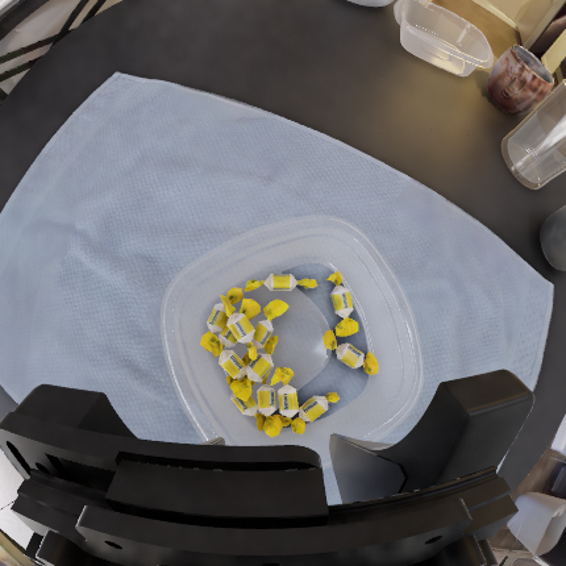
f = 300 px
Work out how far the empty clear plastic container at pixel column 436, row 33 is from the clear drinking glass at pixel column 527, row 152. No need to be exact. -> 0.31 metres
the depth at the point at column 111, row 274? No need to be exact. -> 0.24 metres
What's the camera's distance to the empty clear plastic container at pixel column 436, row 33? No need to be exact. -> 0.37 metres
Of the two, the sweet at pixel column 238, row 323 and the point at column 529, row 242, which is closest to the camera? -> the sweet at pixel column 238, row 323
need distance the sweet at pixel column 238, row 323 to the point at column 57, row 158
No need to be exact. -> 0.30 metres
